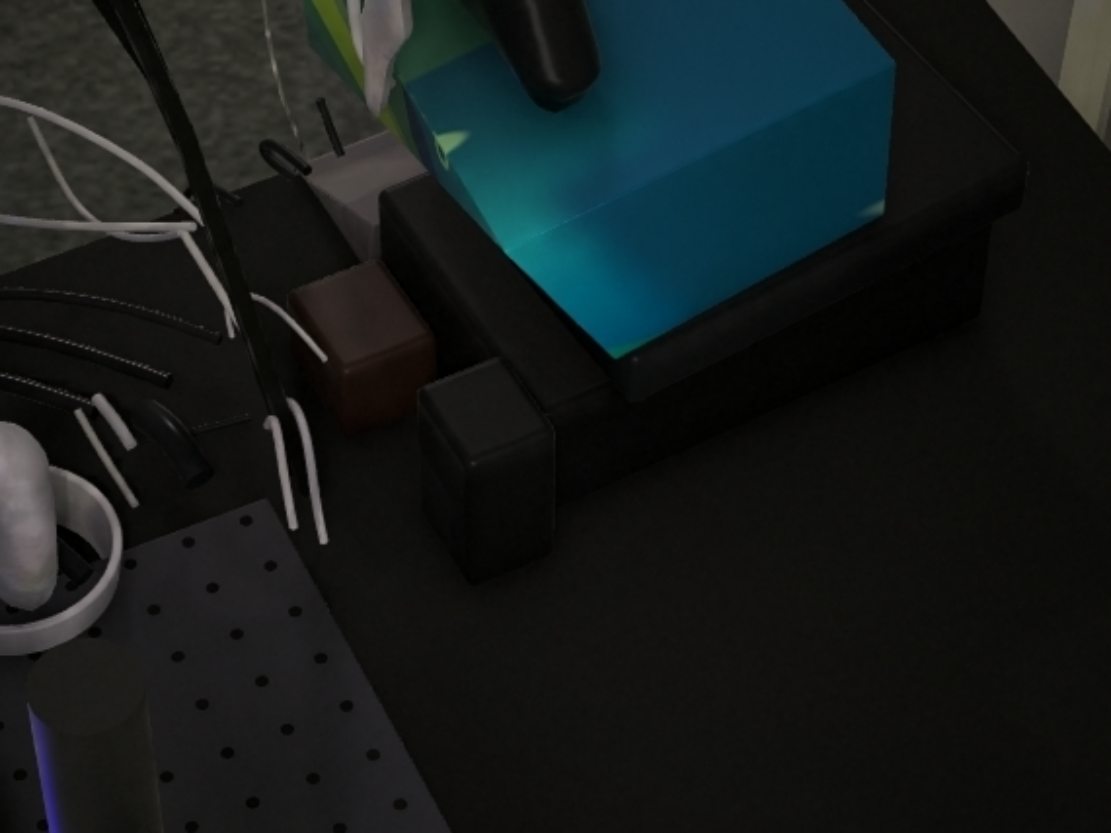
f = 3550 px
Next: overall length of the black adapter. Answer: 0.09m.
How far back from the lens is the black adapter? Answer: 1.42m.
